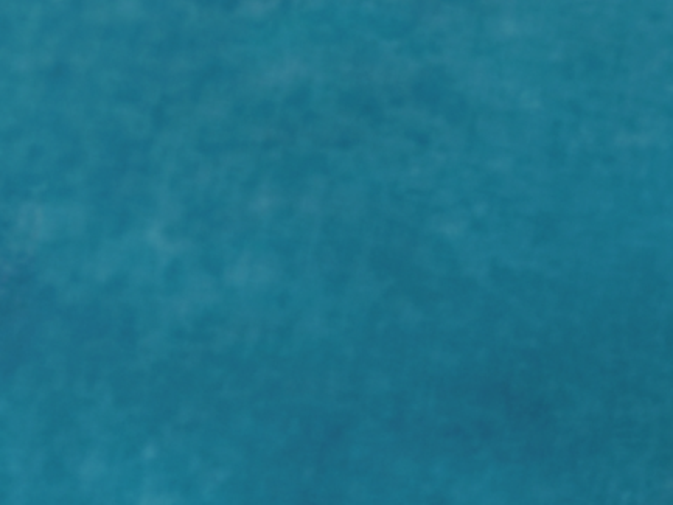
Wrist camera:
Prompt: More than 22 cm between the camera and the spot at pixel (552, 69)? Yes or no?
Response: yes

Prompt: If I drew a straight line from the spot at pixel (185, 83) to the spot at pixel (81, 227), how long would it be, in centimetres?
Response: Looks like 5.9 cm.

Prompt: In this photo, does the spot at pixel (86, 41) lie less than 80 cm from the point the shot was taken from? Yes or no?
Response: yes

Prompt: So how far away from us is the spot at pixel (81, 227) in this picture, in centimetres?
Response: It's roughly 41.4 cm from the lens.

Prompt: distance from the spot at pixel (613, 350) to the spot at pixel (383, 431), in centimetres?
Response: Roughly 8.5 cm.

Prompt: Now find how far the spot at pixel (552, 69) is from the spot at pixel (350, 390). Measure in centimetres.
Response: About 12.8 cm, straight-line.

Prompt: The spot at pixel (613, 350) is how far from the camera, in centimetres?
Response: 45.3 cm or so.

